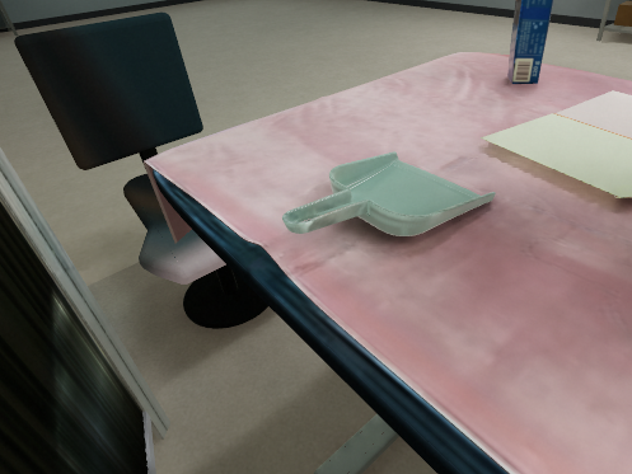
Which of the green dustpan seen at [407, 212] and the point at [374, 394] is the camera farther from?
The green dustpan seen at [407, 212].
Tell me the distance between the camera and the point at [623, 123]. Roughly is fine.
21 in.
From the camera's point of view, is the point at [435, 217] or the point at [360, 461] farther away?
The point at [360, 461].
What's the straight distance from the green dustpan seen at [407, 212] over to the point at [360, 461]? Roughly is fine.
28 in.
